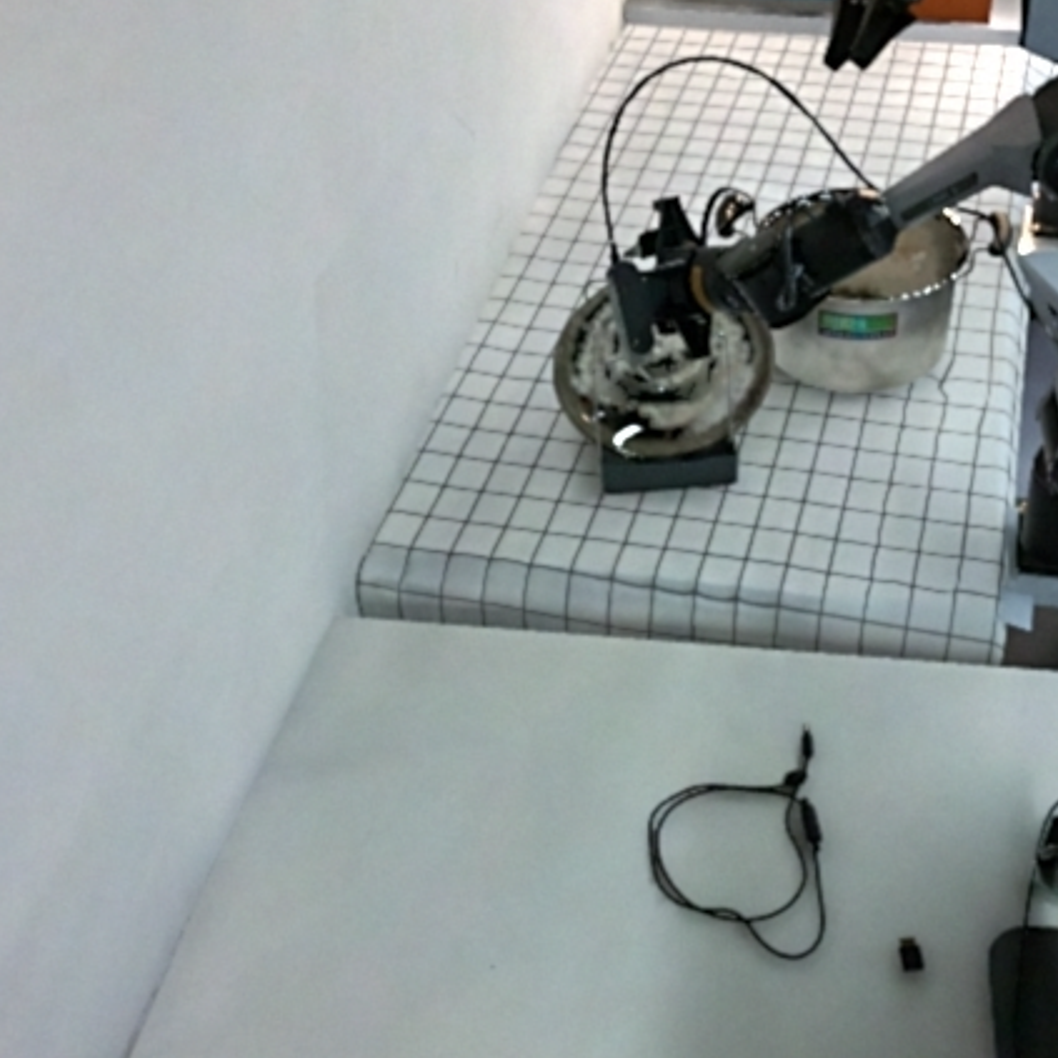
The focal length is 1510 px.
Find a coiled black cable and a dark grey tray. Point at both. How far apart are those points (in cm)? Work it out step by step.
Coiled black cable: pixel (791, 781), depth ≈ 121.1 cm
Dark grey tray: pixel (719, 473), depth ≈ 148.1 cm
Difference in the image plane ≈ 27.4 cm
Depth difference = 148.1 − 121.1 = 27.0 cm
Total distance = √(difference in the image plane² + depth difference²) = √(27.4² + 27.0²) = 38.5 cm
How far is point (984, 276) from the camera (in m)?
1.768
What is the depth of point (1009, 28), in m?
2.260
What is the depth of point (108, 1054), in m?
1.036
